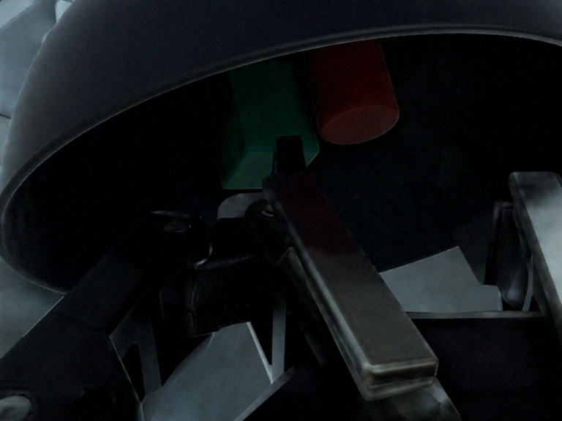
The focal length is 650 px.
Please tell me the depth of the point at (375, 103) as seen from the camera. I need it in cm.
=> It's roughly 19.5 cm from the lens.
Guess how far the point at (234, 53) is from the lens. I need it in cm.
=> Somewhere near 10.8 cm.
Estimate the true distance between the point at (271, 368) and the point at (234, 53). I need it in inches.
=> My estimate is 2.2 in.
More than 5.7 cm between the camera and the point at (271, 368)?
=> yes
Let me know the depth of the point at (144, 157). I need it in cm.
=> The point at (144, 157) sits about 23.7 cm away.
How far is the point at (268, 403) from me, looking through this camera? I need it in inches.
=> Depth: 3.4 in.
